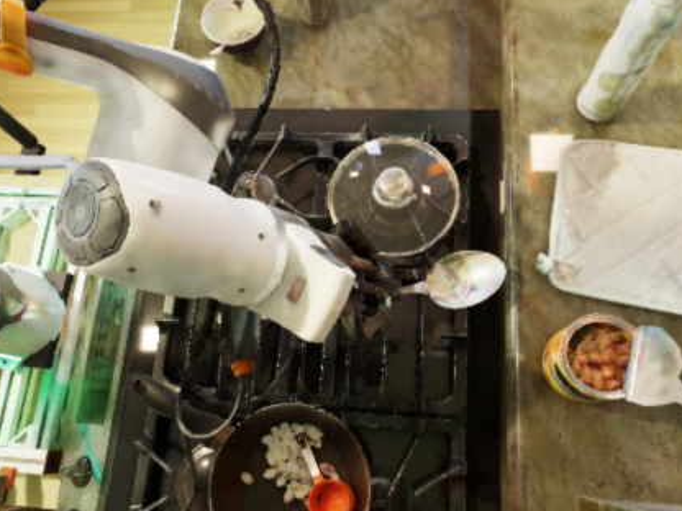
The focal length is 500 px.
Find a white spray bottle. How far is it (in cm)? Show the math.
Location: (617, 72)
Edge pixels: (615, 31), (655, 58)
Apparent size = sqrt((655 - 615)**2 + (58 - 31)**2) = 48 px
Physical size ~ 5.1 cm
Distance = focal length * physical size / apparent size = 500 * 5.1 / 48 = 53.1 cm
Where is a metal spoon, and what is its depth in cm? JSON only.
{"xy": [456, 285], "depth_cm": 58.8}
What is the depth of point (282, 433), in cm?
66.6
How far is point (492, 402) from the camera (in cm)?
71.5
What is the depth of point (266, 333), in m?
0.774
